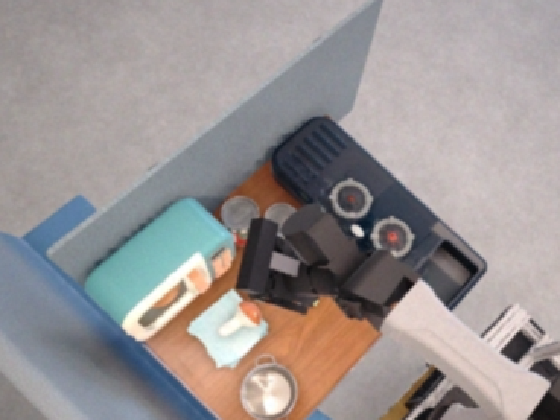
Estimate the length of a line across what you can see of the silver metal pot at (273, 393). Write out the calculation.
Actual span ≈ 10.0 cm
Edge pixels: (251, 416), (289, 371)
Apparent span = √((289 - 251)² + (416 - 371)²) = 59 px
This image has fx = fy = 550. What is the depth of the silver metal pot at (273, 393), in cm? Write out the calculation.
Distance = focal length · actual span / apparent span = 550 · 10.0 / 59 = 93.2 cm
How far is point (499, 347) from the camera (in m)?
1.087
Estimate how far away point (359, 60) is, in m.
1.113
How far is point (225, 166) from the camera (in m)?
0.983
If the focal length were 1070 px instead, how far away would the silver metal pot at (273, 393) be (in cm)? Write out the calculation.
Distance = focal length · actual span / apparent span = 1070 · 10.0 / 59 = 181.4 cm
